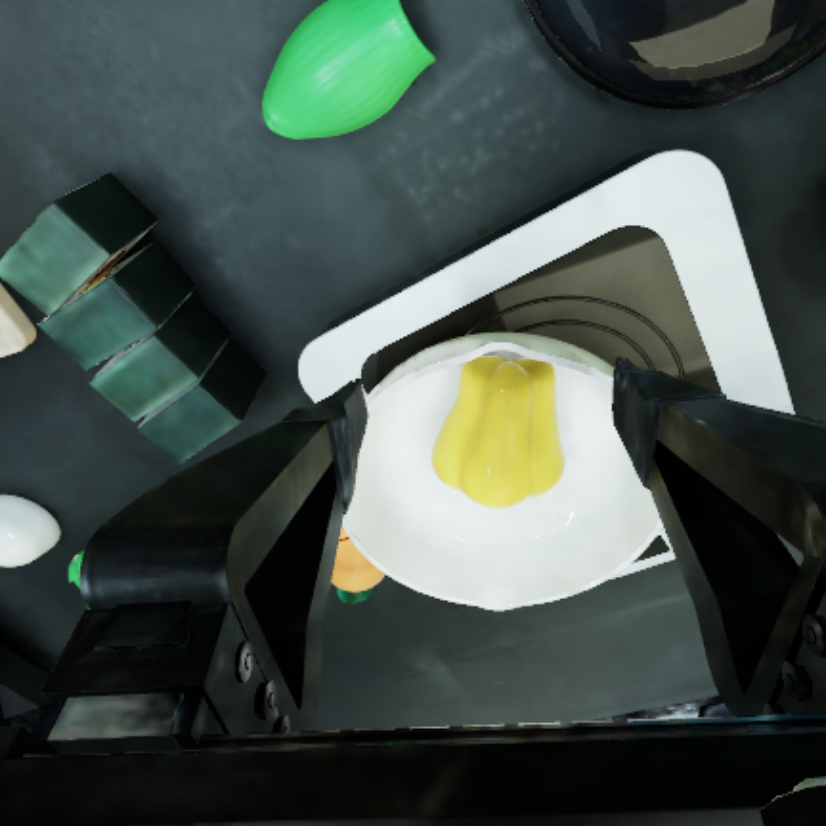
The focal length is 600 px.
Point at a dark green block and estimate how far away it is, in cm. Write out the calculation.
Position in the image: (88, 326)
Edges: (65, 350), (179, 264)
Size in pixels = √((179 − 65)² + (350 − 264)²) = 143 px
Physical size ≈ 5.0 cm
Distance = focal length × physical size ÷ size in pixels = 600 × 5.0 ÷ 143 = 21.0 cm
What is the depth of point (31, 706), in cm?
37.3
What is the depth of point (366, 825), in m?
0.060
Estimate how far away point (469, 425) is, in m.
0.205
